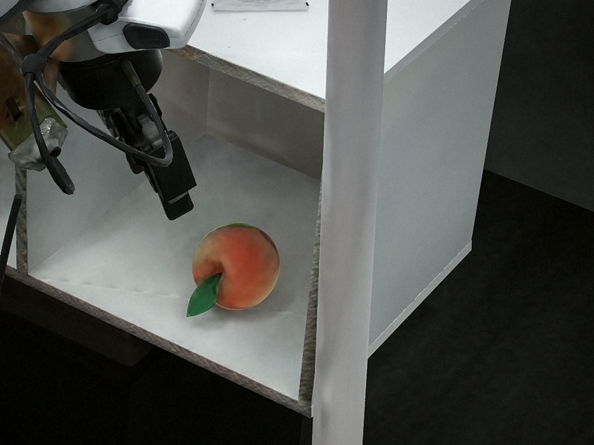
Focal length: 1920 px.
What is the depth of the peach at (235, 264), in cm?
169.7
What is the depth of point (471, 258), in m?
2.642
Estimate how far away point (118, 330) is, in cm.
169.1
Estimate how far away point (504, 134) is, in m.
2.771
